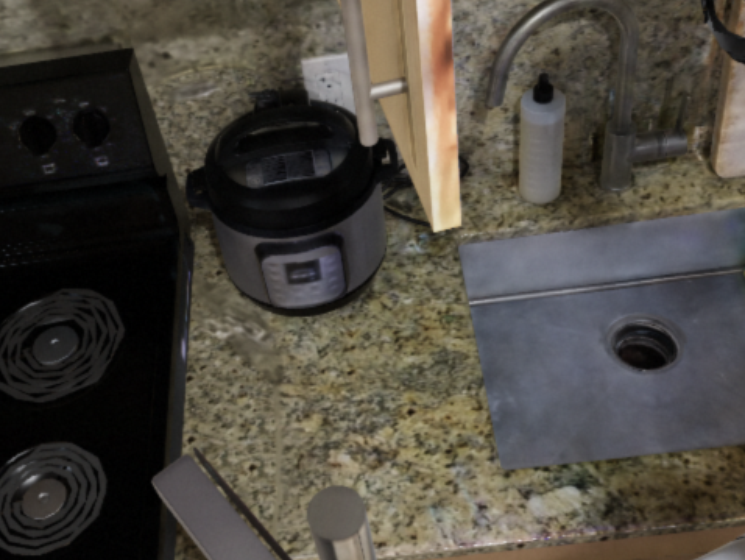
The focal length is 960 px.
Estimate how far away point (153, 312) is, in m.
1.320
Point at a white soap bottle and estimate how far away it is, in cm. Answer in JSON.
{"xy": [544, 184], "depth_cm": 141.1}
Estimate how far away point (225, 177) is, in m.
1.230
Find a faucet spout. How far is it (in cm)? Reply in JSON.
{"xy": [505, 50], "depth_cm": 120.9}
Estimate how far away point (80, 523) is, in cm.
110.1
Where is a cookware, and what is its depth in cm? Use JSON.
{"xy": [245, 175], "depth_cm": 122.8}
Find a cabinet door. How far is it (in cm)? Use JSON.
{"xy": [393, 33], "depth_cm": 58.7}
